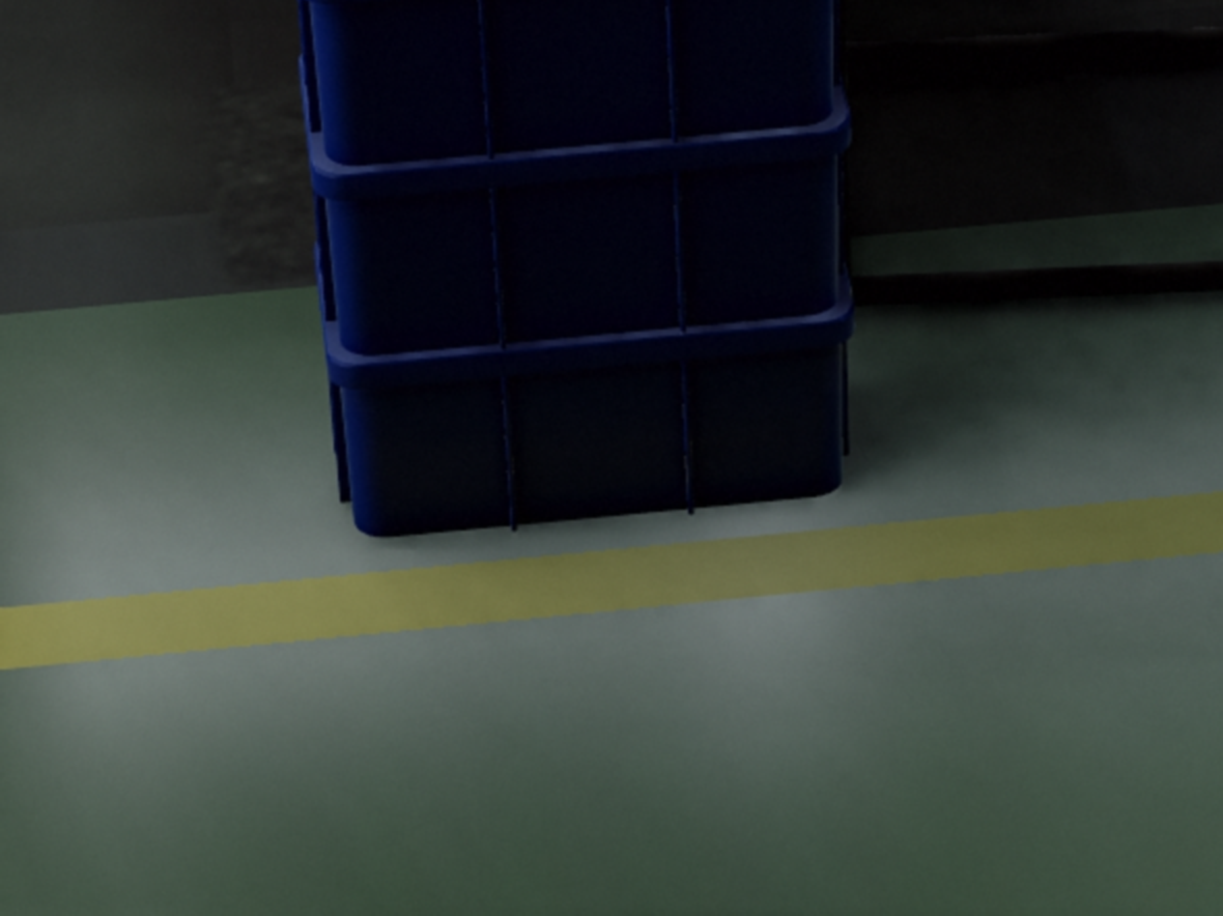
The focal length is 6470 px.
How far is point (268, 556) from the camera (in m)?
4.435
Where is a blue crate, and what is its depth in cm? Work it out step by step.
Pixel: (454, 450)
Edges: (329, 388), (847, 414)
Size in pixels = √((847 - 329)² + (414 - 388)²) = 519 px
True size ≈ 35.6 cm
Depth = focal length · true size / size in pixels = 6470 · 35.6 / 519 = 443.8 cm
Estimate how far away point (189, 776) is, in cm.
424.4
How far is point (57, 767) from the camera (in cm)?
425.4
